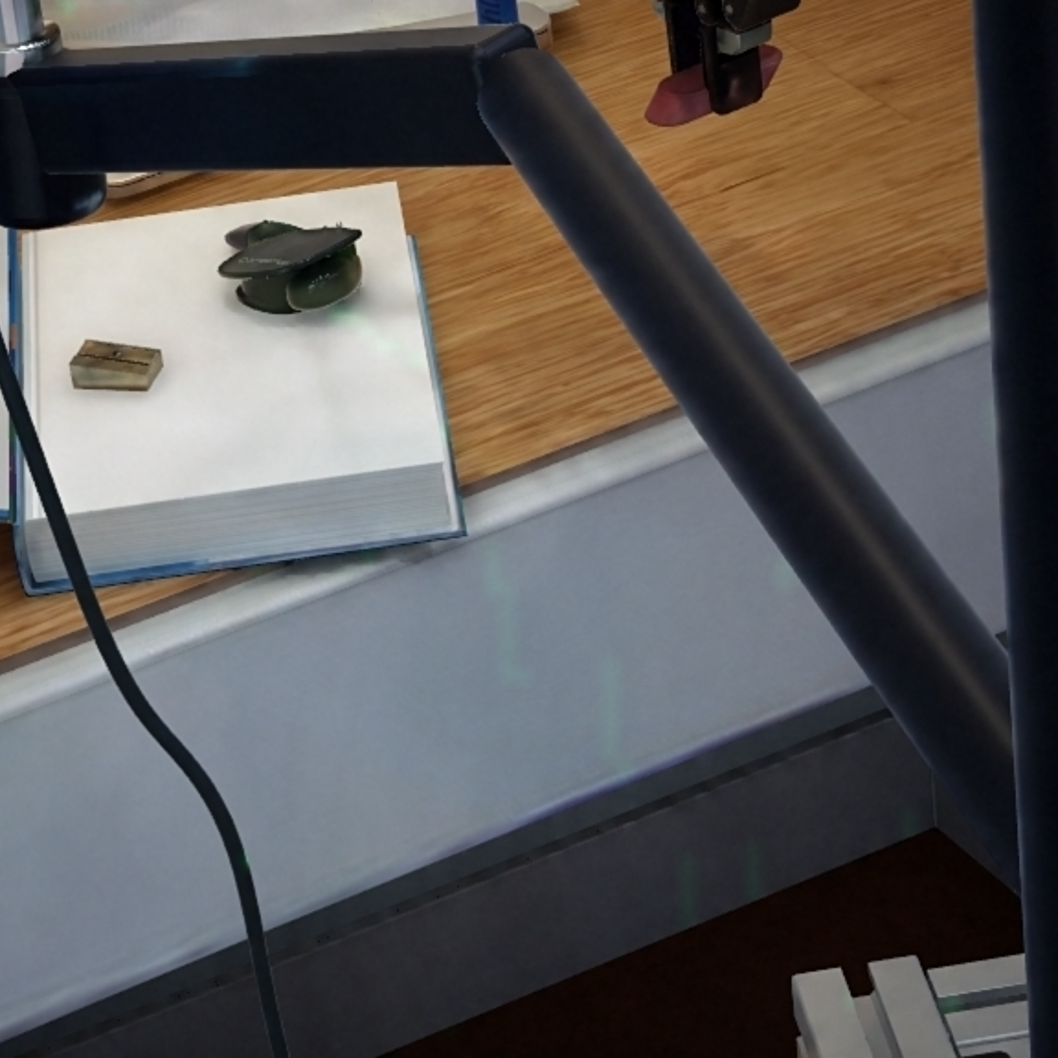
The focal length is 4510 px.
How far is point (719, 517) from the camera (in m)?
1.687
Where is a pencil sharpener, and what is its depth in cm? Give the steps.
Pixel: (103, 357)
Edge pixels: (70, 363), (161, 368)
Size in the image = √((161 - 70)² + (368 - 363)²) = 91 px
Actual size ≈ 3.4 cm
Distance from the camera = focal length · actual size / size in the image = 4510 · 3.4 / 91 = 168.5 cm
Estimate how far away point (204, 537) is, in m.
1.613
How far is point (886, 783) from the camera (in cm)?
265.3
